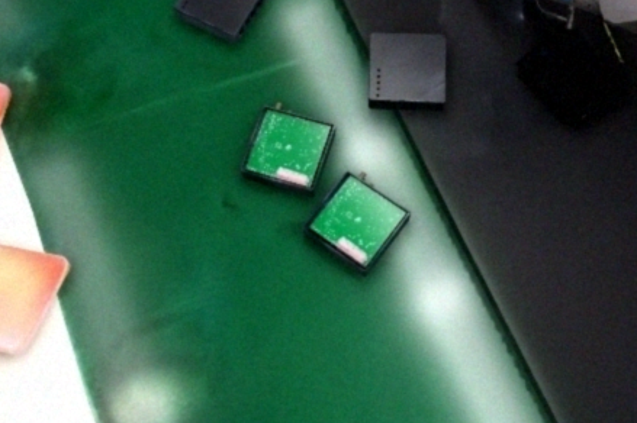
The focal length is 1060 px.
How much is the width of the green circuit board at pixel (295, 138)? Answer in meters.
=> The real-world width of the green circuit board at pixel (295, 138) is close to 0.10 m.
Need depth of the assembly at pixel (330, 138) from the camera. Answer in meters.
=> The assembly at pixel (330, 138) lies at roughly 1.53 m from the camera.
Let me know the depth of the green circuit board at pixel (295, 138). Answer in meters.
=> The distance from the camera to the green circuit board at pixel (295, 138) is 1.54 m.
